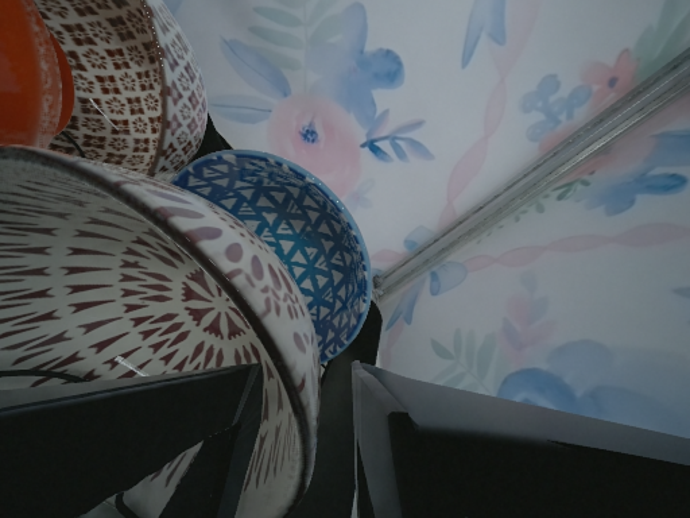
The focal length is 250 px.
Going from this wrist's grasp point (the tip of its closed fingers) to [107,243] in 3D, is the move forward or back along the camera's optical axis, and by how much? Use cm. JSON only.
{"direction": "forward", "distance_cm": 2.3}

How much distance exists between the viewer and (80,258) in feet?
0.285

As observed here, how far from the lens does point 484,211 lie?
356 mm

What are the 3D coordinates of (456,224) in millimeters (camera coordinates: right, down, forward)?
(173, -54, 388)

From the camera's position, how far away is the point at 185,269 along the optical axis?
0.331 ft

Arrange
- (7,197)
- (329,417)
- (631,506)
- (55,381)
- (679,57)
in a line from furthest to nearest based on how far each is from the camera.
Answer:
(679,57) → (329,417) → (55,381) → (7,197) → (631,506)

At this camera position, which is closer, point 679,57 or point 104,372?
point 104,372

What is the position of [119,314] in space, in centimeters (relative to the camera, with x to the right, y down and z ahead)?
(-9.3, 2.3, 10.3)

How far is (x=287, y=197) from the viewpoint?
0.487 ft

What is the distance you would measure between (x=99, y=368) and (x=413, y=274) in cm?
38.6

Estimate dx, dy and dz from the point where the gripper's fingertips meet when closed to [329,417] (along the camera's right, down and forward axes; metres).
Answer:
(0.002, 0.048, 0.065)

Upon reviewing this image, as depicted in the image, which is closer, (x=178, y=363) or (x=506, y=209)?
(x=178, y=363)

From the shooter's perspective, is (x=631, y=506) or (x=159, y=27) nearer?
(x=631, y=506)

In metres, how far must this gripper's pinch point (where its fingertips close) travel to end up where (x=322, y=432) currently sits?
0.078

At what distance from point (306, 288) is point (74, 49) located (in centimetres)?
19.2

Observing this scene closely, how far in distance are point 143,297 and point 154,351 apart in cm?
2.5

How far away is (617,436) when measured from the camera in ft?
0.041

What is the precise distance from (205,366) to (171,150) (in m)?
0.103

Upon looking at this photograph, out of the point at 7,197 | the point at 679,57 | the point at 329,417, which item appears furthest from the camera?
the point at 679,57

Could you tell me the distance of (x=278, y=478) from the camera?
0.228 ft

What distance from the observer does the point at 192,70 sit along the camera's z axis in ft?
0.395

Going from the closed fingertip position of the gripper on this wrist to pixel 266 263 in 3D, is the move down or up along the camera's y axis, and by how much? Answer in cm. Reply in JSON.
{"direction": "up", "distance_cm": 3.4}

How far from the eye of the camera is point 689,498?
0.9cm

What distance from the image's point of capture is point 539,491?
0.045 feet

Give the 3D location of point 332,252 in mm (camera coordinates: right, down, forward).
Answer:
(-8, -4, 158)

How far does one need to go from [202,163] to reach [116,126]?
0.365ft

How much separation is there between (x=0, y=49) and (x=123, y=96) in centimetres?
11.8
